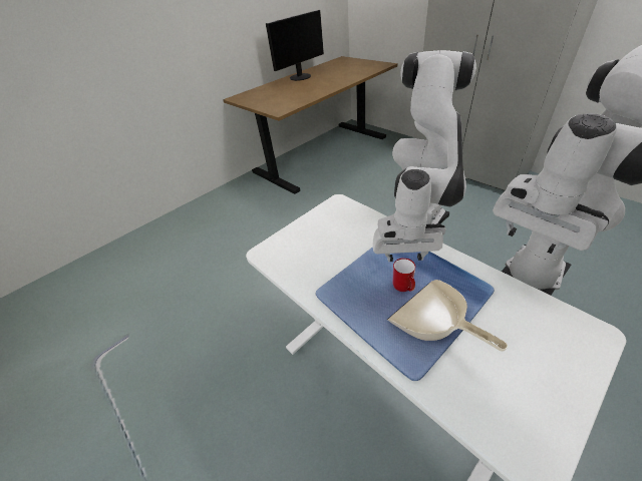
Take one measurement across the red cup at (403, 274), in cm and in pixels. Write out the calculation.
Real span ≈ 10.8 cm
Opposite edges: (403, 258), (403, 291)
Span in the image = 291 - 258 = 33 px
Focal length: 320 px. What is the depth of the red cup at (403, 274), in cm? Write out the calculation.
Distance = focal length * real span / span in the image = 320 * 10.8 / 33 = 104.7 cm
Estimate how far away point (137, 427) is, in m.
1.529
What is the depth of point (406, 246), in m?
0.933
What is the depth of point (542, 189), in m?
0.647
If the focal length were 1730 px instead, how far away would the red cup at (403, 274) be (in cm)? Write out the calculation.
Distance = focal length * real span / span in the image = 1730 * 10.8 / 33 = 566.2 cm
